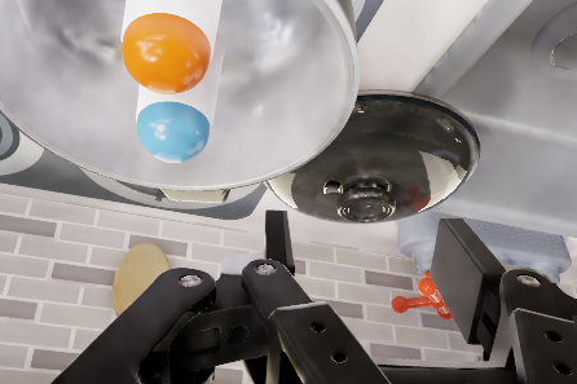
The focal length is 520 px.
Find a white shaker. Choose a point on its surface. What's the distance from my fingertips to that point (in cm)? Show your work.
Where the fingertips would meet: pixel (357, 238), depth ≈ 17.0 cm
White shaker: pixel (185, 0), depth ≈ 15.9 cm
Forward = object depth - fingertip depth = 15.9 - 17.0 = -1.1 cm
Right of the fingertips ≈ -5.5 cm
Down from the fingertips ≈ -7.3 cm
Straight-line distance = √(forward² + right² + down²) = √((-1.1)² + (-5.5)² + (-7.3)²) = 9.2 cm
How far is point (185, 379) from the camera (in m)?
0.120
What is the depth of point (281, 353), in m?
0.098
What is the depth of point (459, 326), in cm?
14.3
